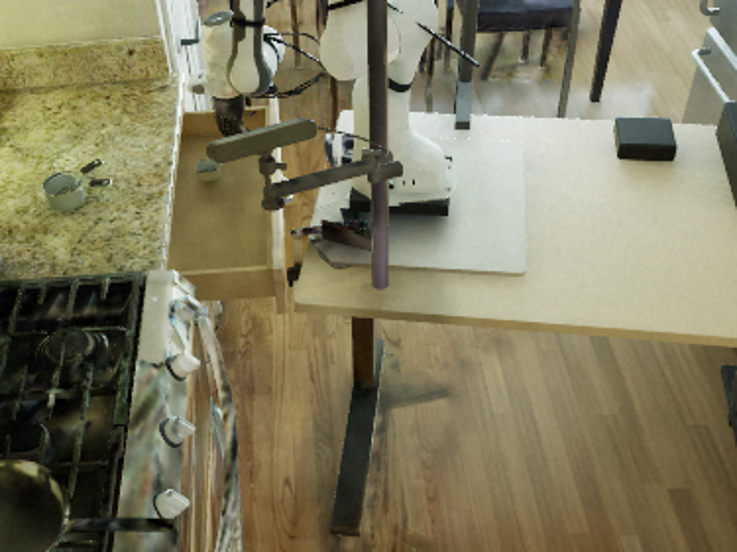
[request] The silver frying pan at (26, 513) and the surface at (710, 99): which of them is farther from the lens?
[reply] The surface at (710, 99), it's more distant.
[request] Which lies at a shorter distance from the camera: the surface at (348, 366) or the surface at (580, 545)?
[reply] The surface at (580, 545) is the nearer one.
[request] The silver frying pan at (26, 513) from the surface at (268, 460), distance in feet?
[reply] Roughly 4.1 ft.
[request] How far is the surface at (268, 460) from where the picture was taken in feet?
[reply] Maybe 8.3 ft.
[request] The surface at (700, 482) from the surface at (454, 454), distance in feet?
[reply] That's roughly 2.1 ft.
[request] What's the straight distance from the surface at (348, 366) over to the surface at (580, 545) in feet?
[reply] About 2.8 ft, straight-line.
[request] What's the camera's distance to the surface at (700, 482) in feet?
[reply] Close to 8.2 ft.
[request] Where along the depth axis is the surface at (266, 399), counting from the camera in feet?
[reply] The depth is 8.9 ft.
